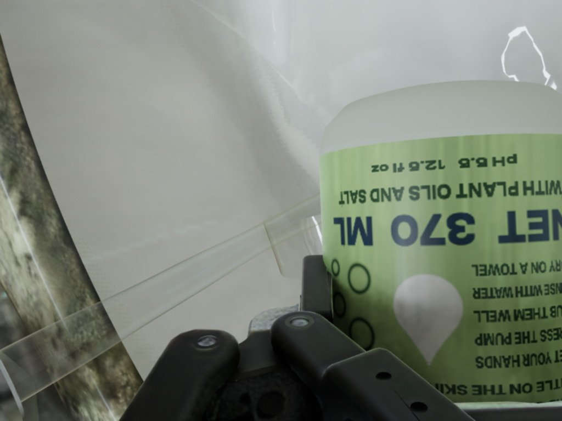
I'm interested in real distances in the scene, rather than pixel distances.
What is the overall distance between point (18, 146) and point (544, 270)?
0.590 feet

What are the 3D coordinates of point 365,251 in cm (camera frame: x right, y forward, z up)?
(1.9, 13.3, -0.9)

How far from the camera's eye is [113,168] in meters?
0.273

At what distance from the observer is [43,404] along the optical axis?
228mm

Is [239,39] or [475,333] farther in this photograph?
[239,39]

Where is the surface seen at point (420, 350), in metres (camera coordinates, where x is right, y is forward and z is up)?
(0.030, 0.125, -0.030)

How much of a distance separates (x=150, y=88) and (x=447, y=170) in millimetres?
193

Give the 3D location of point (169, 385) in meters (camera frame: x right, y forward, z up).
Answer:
(-0.019, 0.100, -0.030)

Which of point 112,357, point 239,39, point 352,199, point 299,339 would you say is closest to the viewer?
point 299,339

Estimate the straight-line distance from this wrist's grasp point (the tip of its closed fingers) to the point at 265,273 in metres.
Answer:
0.148

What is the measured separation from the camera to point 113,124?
27.3cm

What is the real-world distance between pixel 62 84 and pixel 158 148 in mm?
53

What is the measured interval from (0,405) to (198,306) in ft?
0.539

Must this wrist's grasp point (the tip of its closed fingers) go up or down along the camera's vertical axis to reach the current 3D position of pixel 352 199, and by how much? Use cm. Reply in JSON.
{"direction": "up", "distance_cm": 2.0}

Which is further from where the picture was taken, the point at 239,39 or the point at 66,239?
the point at 239,39

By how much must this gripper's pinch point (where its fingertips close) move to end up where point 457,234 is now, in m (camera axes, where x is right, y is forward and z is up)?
(-0.009, -0.045, 0.013)

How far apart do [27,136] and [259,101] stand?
0.125m

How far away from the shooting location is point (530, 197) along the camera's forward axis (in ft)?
0.402

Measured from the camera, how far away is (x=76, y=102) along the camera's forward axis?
26.1 cm

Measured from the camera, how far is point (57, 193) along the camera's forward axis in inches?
10.09

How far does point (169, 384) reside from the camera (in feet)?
0.329

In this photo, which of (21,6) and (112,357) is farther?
(21,6)

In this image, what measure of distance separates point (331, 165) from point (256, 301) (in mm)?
165

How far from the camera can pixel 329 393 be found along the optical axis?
0.316 ft

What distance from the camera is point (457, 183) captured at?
123 millimetres

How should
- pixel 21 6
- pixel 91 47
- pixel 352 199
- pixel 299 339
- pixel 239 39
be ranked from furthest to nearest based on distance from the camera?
1. pixel 239 39
2. pixel 91 47
3. pixel 21 6
4. pixel 352 199
5. pixel 299 339

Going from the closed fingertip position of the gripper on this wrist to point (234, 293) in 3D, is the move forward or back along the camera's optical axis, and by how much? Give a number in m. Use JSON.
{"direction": "forward", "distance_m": 0.126}
